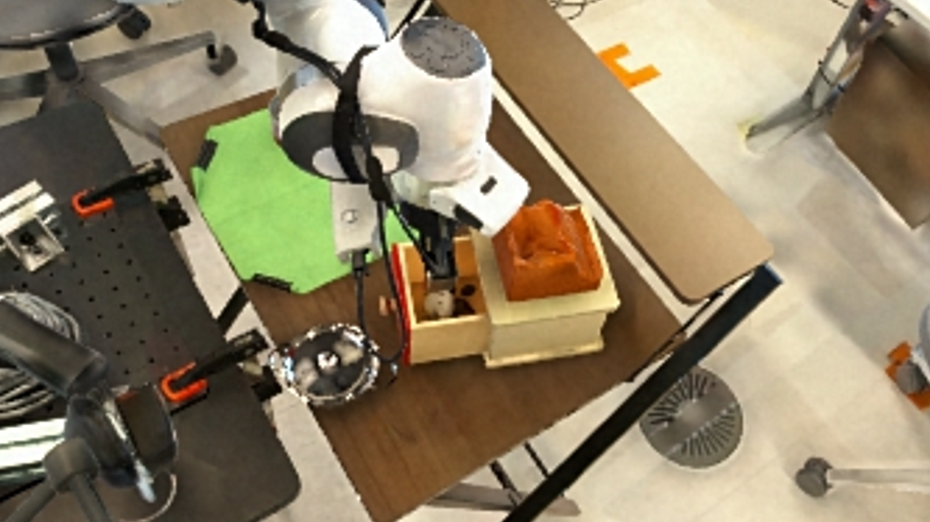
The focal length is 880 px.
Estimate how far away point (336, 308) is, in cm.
107.7
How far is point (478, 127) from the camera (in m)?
0.749
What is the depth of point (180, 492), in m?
0.859
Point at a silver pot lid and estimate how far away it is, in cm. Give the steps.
Position in the image: (339, 372)
Edge pixels: (282, 364), (371, 364)
Size in pixels = 371 - 282 = 89 px
Physical size: about 9.8 cm
Depth = focal length * physical size / size in pixels = 880 * 9.8 / 89 = 96.9 cm
